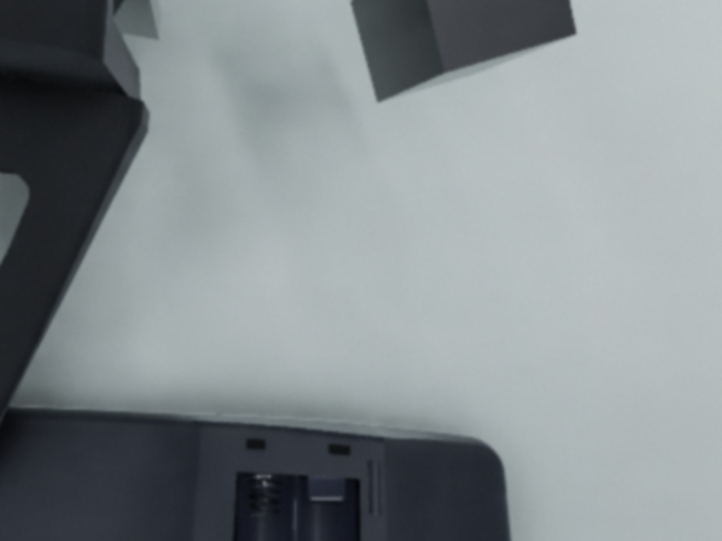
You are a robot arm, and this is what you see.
Looking at the spot at pixel <178, 417> and the spot at pixel <33, 165>, what sits nearer the lens is the spot at pixel <33, 165>.
The camera is separated from the spot at pixel <196, 532> by 125 mm.
Taking depth into account, the spot at pixel <97, 507> and the spot at pixel <11, 454> are 20 mm apart.
In camera coordinates, the spot at pixel <97, 507> has a depth of 126 mm.
From the viewpoint of this photo, the spot at pixel <26, 94> is 97 mm away.
The spot at pixel <11, 454> appears at a camera distance of 127 mm.
